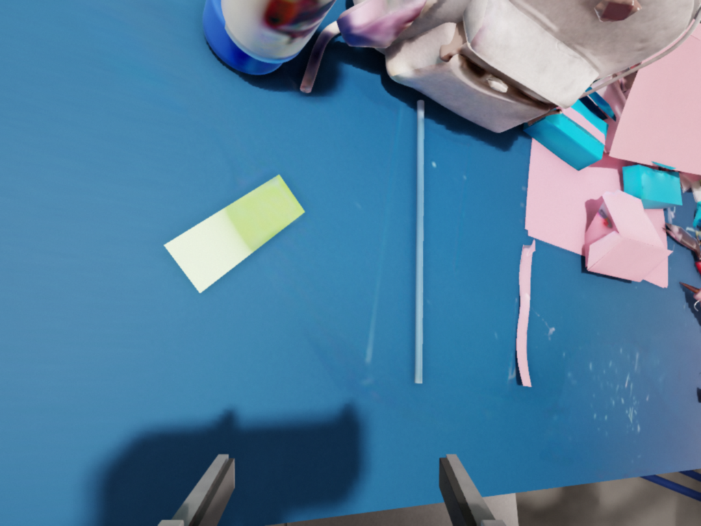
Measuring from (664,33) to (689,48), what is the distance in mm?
281

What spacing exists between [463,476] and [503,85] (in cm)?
31.5

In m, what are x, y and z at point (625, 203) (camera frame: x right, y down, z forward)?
(0.342, -0.074, 0.530)

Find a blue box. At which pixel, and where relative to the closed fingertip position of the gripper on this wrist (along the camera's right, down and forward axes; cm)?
[662,191], offset (43.9, -18.3, 42.2)

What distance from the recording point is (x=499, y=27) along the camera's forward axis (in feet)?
0.992

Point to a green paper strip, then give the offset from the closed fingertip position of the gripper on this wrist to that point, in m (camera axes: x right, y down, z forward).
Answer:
(224, 244), offset (-0.090, -0.098, 0.151)

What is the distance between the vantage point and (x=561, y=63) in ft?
1.127

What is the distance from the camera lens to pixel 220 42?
12.51 inches

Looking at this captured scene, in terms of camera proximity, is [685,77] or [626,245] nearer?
[626,245]

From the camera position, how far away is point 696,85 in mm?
541

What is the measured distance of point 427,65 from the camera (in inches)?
14.13

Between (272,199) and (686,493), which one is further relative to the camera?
(686,493)

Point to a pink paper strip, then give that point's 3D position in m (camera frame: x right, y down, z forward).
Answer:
[523, 371], at (0.182, 0.114, 0.449)

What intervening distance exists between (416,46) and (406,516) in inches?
30.32

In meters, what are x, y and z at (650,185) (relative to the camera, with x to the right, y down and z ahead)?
(0.409, -0.105, 0.581)

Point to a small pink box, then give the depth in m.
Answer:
[619,244], 0.489 m

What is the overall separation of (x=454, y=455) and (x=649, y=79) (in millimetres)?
541

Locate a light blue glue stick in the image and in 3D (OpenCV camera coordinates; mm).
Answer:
(418, 323), at (63, 56, 394)

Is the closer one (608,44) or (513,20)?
(513,20)

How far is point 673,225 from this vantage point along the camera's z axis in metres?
0.633

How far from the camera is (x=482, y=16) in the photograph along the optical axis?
11.67 inches

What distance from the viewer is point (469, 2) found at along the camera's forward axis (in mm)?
308

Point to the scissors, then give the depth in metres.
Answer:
(689, 240), 0.650 metres
